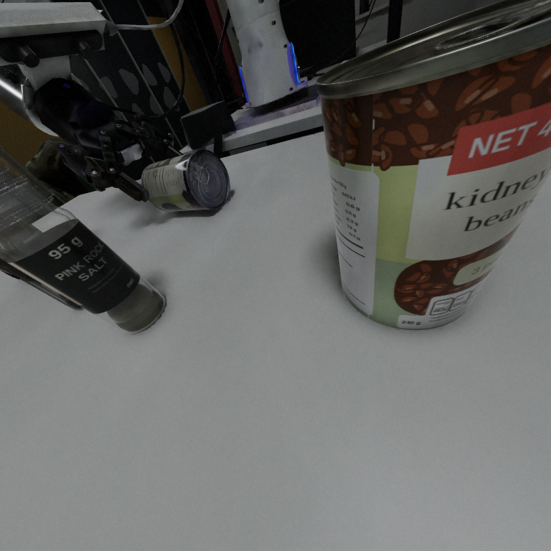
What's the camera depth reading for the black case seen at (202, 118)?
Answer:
538 mm
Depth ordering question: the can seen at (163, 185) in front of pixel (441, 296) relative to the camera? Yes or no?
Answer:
No
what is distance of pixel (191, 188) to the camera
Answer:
258 mm
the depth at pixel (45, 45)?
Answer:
224 mm
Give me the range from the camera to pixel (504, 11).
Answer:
71 mm
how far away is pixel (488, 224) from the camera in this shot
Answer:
65 mm
